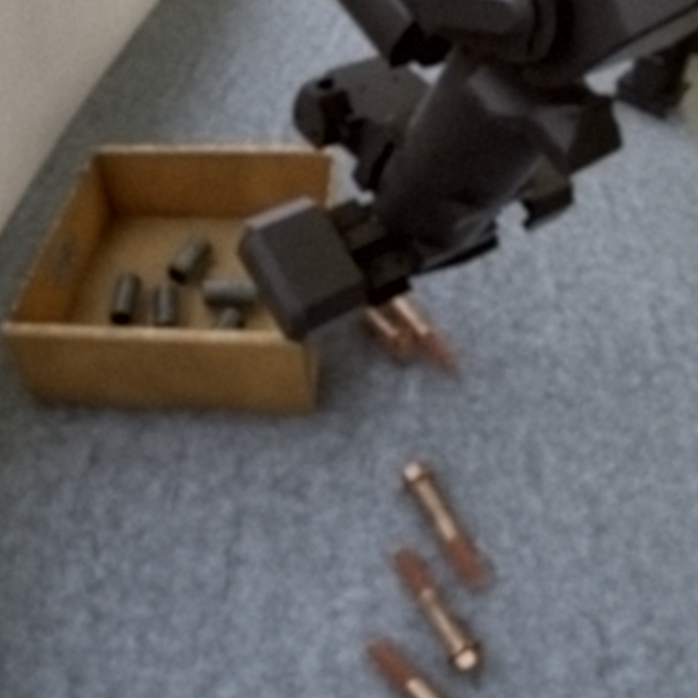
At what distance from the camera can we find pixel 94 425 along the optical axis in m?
0.44

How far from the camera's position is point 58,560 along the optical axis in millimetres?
385

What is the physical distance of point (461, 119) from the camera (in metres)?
0.28

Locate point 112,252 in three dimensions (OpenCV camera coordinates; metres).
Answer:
(-0.176, -0.069, 0.542)

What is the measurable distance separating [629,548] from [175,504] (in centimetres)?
25.1

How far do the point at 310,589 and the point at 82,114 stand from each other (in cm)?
51.8

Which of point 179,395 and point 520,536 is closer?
point 520,536

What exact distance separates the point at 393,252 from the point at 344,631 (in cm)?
19.0

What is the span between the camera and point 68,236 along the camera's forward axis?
0.56 m

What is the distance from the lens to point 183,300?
50.9 cm

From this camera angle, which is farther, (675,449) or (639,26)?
(675,449)

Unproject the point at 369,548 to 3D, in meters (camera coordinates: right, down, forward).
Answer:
(0.010, 0.105, 0.391)

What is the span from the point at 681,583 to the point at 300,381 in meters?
0.24

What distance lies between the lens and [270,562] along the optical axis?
1.268 feet

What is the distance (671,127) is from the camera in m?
0.67

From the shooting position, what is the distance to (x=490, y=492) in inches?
16.23

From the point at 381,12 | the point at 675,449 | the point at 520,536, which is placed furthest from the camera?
the point at 675,449
